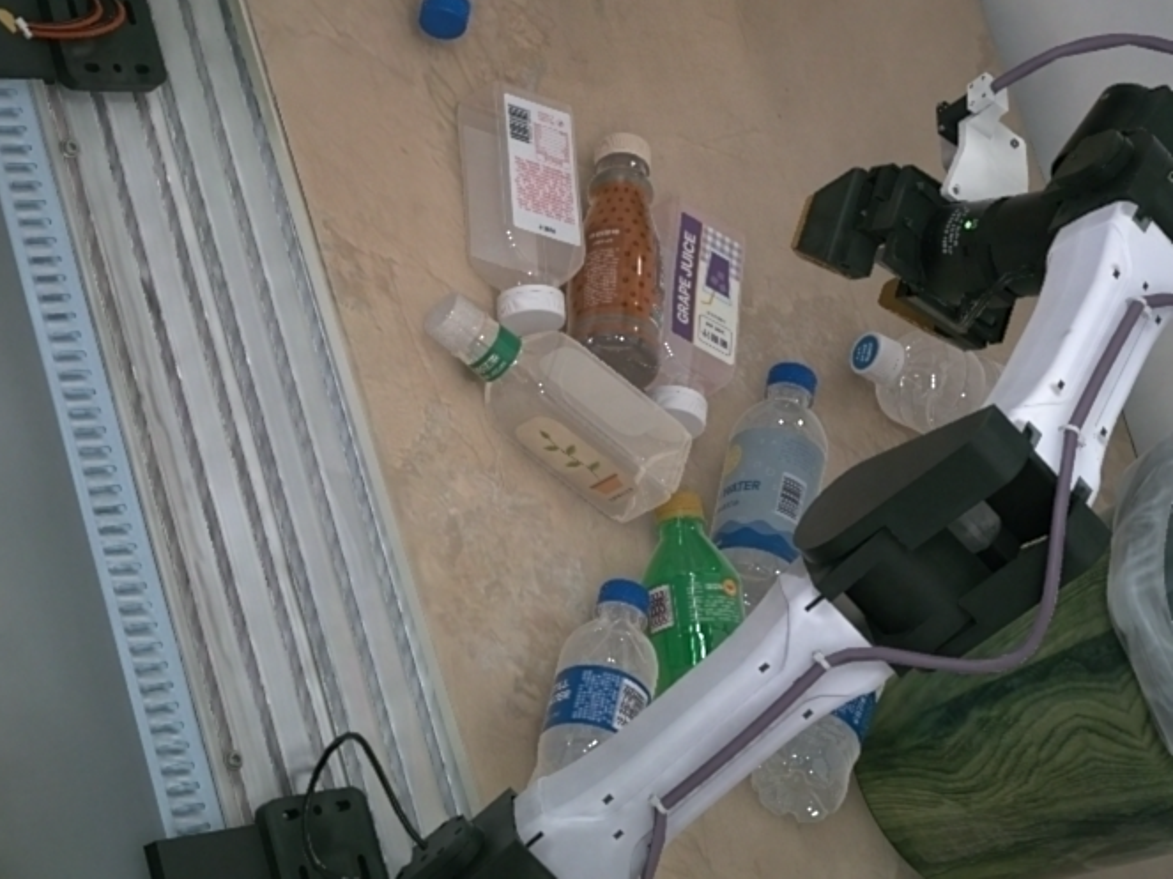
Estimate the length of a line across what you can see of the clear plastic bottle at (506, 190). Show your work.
Physical size ≈ 7.1 cm
Opposite edges: (463, 194), (578, 186)
Size in the image = √((578 - 463)² + (194 - 186)²) = 115 px
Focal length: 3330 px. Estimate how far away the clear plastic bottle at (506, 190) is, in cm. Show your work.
Depth = focal length × physical size / size in the image = 3330 × 7.1 / 115 = 205.6 cm
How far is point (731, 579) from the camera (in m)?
1.96
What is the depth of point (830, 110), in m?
2.29
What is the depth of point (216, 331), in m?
1.86
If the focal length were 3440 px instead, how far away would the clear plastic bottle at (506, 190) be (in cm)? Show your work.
Depth = focal length × physical size / size in the image = 3440 × 7.1 / 115 = 212.4 cm
